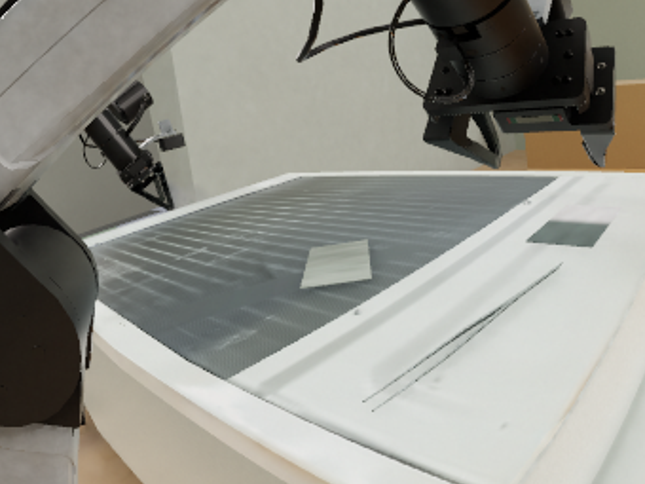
### Could you check if the grey rectangular plate at (317, 268) is closer to the camera than 890mm?
Yes

### Quick one: pixel (188, 372) nearer the lens than pixel (346, 481)?
No

### Let me know the depth of the long thin strips at (488, 316). Reply in plain English.
Approximately 258mm.

### Pixel (143, 323) and pixel (414, 228): which one is nearer to the camera? Reply in plain English.
Should be pixel (143, 323).

### Give an estimate of the distance between pixel (188, 372) and pixel (367, 355). Reply in plain English.
Best guess: 95mm.

### distance camera pixel (532, 287)
Reply in plain English.
281mm, roughly.

### How far off is pixel (473, 287) from whoever took this picture? Reply in plain English.
Pixel (473, 287) sits about 303mm away.

